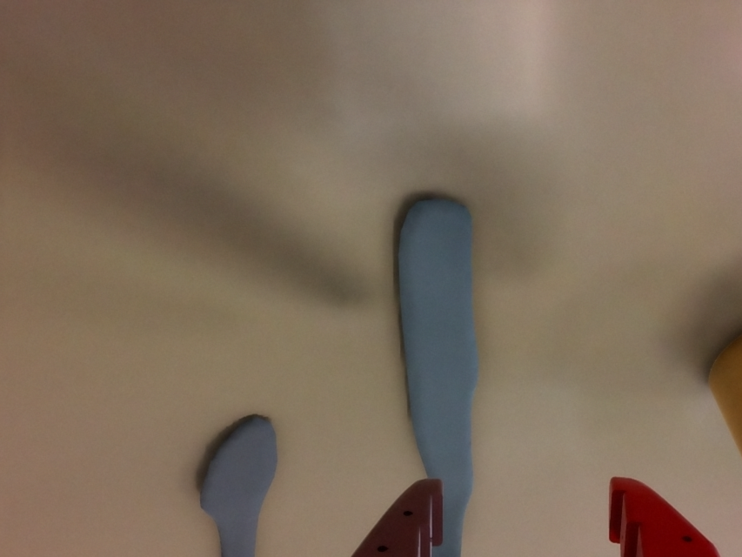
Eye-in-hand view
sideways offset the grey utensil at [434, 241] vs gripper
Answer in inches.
Left 0.6in
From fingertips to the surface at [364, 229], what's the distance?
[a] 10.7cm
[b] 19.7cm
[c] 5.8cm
[c]
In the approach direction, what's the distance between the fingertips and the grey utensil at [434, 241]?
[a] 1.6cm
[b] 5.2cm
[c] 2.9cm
[a]
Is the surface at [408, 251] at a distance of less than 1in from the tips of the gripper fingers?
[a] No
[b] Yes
[a]
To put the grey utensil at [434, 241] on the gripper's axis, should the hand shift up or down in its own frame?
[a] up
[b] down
[a]
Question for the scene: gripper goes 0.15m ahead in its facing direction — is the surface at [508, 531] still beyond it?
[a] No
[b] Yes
[a]
